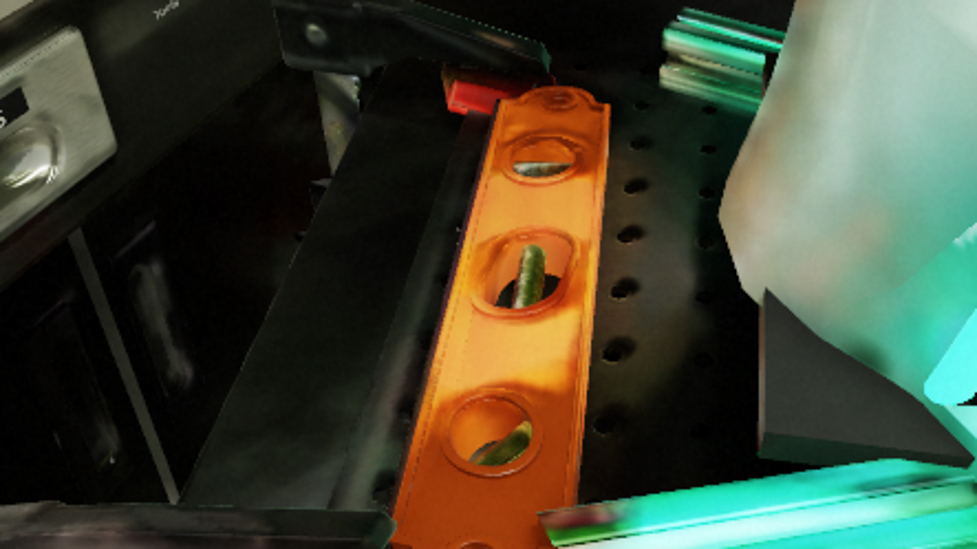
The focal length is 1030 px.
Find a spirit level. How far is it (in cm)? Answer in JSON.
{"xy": [486, 530], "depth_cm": 21.9}
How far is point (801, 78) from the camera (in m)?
0.242
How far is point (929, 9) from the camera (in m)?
0.201
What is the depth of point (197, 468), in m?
0.267
